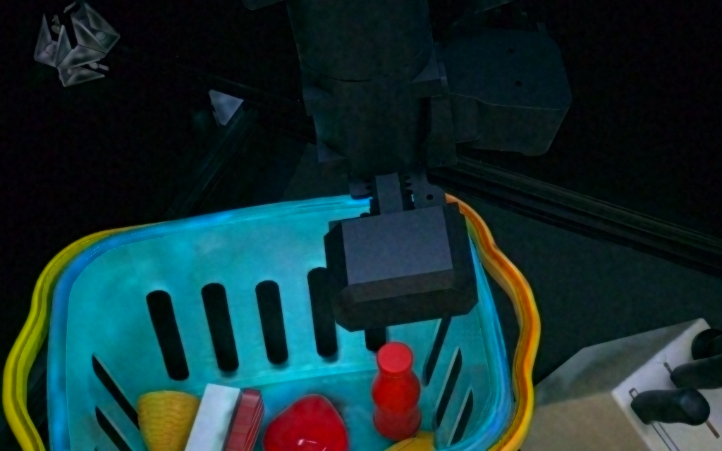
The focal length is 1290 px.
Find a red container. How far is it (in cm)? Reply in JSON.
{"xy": [395, 387], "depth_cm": 74.7}
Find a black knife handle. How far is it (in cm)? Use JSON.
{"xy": [684, 412], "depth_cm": 60.1}
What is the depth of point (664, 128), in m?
0.811
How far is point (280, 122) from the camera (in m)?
0.941
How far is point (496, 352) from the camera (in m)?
0.674
